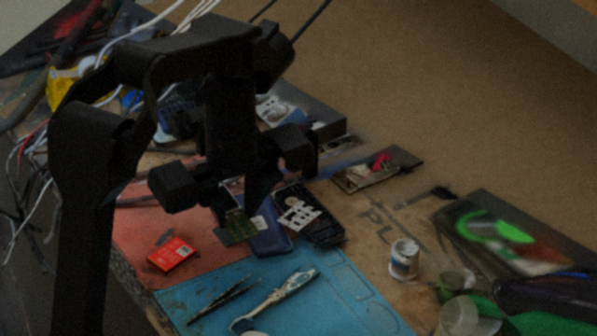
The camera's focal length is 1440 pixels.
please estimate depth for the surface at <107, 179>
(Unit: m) 1.29
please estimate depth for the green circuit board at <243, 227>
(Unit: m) 1.67
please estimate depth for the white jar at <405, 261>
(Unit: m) 1.68
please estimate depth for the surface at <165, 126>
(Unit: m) 1.88
